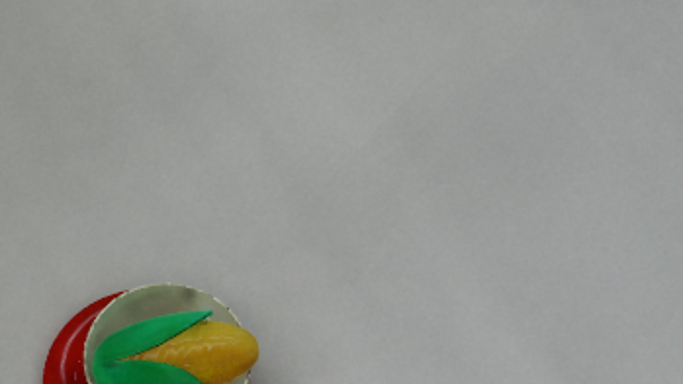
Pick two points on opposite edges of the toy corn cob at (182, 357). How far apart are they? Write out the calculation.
Real size ≈ 7.9 cm
Edge pixels: (92, 373), (257, 345)
Size in pixels = √((257 - 92)² + (373 - 345)²) = 167 px
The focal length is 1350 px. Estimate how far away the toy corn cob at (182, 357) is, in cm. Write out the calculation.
Depth = focal length · real size / size in pixels = 1350 · 7.9 / 167 = 63.9 cm
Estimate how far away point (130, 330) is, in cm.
63.9
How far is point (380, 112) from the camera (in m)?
0.778
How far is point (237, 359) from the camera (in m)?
0.639
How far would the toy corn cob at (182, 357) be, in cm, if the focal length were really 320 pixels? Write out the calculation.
Depth = focal length · real size / size in pixels = 320 · 7.9 / 167 = 15.1 cm
